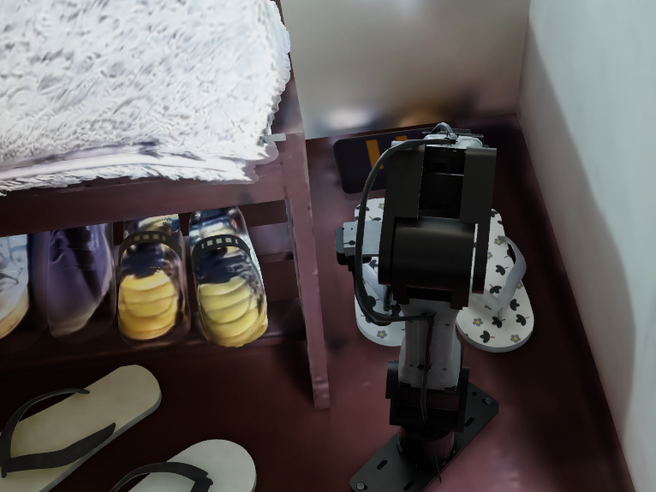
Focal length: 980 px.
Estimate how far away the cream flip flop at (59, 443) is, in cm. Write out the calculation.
True size ≈ 10.0 cm
Opposite edges: (27, 401), (77, 467)
Size in the image = √((77 − 27)² + (467 − 401)²) = 83 px
Depth = focal length × true size ÷ size in the image = 980 × 10.0 ÷ 83 = 118.1 cm
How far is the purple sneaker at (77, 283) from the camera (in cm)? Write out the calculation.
True size ≈ 7.7 cm
Opposite edges: (47, 283), (115, 283)
Size in the image = 115 − 47 = 68 px
Depth = focal length × true size ÷ size in the image = 980 × 7.7 ÷ 68 = 111.0 cm
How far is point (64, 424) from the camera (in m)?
1.176
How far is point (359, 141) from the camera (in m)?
1.431
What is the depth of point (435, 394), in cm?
103.3
